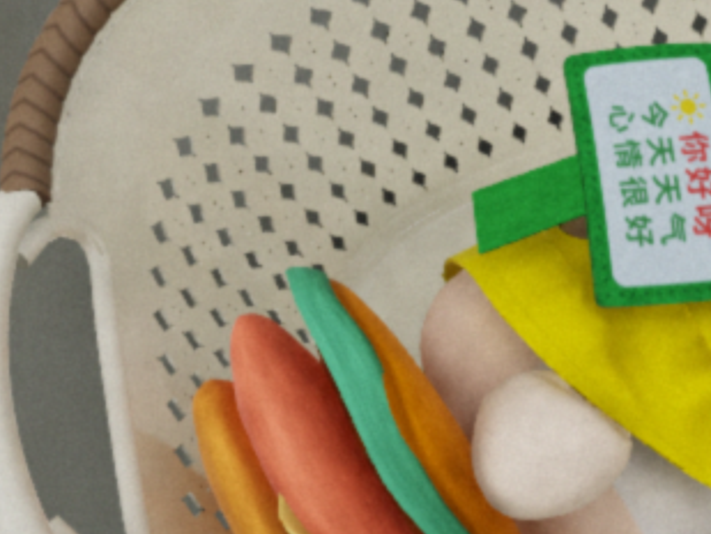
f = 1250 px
* **farthest of the colourful plush toy at (622, 277) and the point at (341, 268):** The point at (341, 268)
* **estimated depth of the point at (647, 314):** 26.5 centimetres
* **more distant: the point at (557, 169) or the point at (143, 164):** The point at (143, 164)
* **depth at the point at (67, 134):** 29.5 centimetres
